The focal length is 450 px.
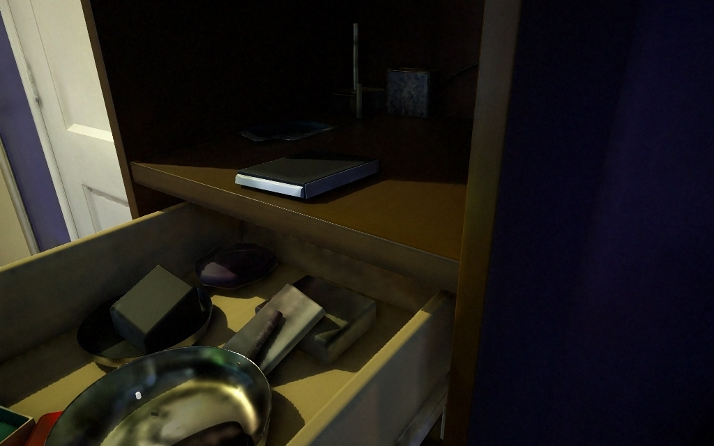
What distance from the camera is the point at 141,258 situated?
1.394 feet

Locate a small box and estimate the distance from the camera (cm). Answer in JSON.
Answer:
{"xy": [404, 97], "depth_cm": 61.0}

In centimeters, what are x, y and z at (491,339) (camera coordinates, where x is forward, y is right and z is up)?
(27.4, 8.2, -7.1)

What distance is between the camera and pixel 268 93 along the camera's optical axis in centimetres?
54.1

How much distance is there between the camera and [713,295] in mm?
531

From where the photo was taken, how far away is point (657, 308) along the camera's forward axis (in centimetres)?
57.2

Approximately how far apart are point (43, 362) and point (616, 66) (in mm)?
560

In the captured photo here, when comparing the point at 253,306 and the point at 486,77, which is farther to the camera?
the point at 253,306

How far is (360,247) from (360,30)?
0.469 m

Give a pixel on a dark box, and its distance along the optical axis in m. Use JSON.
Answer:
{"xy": [155, 301], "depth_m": 0.365}

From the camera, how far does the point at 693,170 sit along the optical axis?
50.1cm

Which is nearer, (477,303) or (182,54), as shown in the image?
(477,303)

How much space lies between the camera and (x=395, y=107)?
24.53 inches

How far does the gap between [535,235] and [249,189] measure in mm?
212

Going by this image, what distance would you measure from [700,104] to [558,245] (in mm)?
251

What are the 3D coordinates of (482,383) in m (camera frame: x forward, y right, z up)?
(0.280, 0.078, -0.100)

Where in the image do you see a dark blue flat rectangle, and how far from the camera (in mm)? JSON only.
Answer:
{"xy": [256, 131], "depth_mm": 500}

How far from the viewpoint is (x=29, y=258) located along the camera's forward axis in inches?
13.82

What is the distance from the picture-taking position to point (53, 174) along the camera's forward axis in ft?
5.157

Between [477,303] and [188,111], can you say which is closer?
[477,303]
